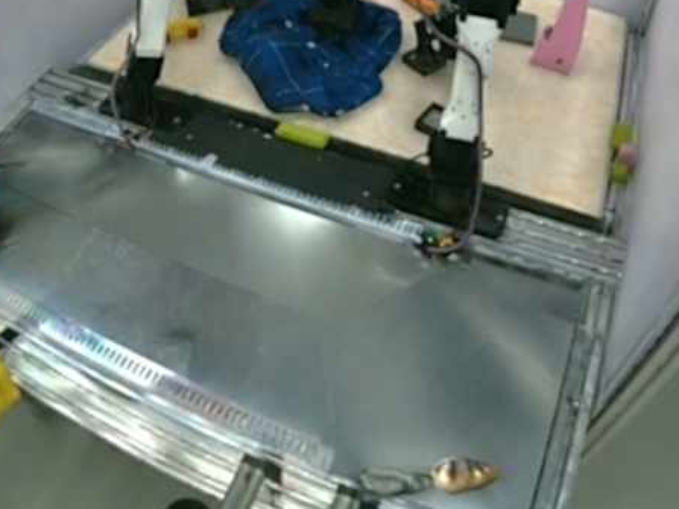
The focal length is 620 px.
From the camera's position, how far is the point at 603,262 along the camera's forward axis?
0.945m

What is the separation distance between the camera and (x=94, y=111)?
3.868 ft

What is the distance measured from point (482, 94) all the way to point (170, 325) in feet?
1.825

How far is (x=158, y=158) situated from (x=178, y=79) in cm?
21.8

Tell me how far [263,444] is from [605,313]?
1.754ft

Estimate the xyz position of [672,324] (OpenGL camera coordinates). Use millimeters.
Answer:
(387, -92, -658)

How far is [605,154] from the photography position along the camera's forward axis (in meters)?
1.091

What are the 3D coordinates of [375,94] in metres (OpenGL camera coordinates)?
(0.068, 0.307, -1.172)

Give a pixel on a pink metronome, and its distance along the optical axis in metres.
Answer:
(565,38), 1.167 metres

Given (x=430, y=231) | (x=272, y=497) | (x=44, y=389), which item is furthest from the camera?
(x=430, y=231)

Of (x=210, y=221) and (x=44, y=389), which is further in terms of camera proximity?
(x=210, y=221)

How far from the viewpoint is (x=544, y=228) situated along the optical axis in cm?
99.0

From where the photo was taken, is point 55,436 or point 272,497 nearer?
point 272,497

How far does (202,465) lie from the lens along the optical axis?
77.3 centimetres

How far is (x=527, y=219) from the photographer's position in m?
1.011

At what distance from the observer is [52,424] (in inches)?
61.90

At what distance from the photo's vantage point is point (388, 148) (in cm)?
110.4

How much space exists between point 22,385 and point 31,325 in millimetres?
102
